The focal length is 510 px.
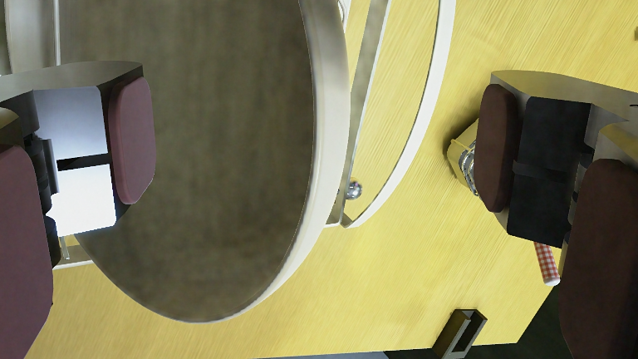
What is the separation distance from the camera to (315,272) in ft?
1.779

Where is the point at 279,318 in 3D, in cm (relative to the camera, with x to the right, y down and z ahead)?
(-4.3, 15.1, 54.9)

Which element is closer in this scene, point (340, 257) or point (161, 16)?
point (161, 16)

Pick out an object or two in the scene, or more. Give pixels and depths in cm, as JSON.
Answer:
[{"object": "white dish rack", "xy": [362, 88], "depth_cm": 35.3}, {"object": "dark rectangular holder", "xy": [463, 335], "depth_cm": 76.1}]

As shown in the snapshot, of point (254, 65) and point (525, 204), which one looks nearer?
point (525, 204)

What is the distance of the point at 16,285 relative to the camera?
0.071 m

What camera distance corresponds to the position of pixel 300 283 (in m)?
0.539

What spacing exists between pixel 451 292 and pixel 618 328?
2.211ft

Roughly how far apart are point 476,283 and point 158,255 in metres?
0.563

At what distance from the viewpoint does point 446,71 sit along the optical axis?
0.500 meters

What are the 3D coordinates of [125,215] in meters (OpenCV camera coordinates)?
(-0.109, 0.020, 0.286)

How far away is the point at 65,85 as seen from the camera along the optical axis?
109 millimetres

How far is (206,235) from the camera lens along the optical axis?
0.254 m

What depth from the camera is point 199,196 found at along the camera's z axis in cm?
25.0

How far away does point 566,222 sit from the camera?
111mm

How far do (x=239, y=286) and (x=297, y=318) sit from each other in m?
0.351

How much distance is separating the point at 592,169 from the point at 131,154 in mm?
99
